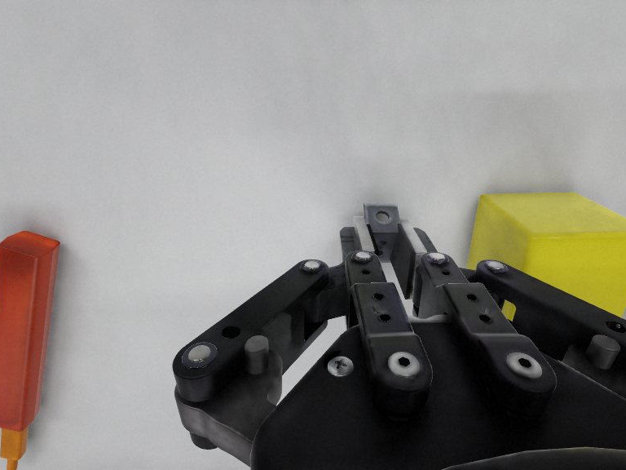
Between the point at (161, 207) and the point at (53, 367), the nearer to the camera turns out to be the point at (161, 207).
The point at (266, 198) is at a depth of 7 in.
The z-distance from the camera to the point at (246, 445) is 3 in.
When the point at (227, 296) and the point at (112, 68) are compared by camera distance, the farther is the point at (227, 296).
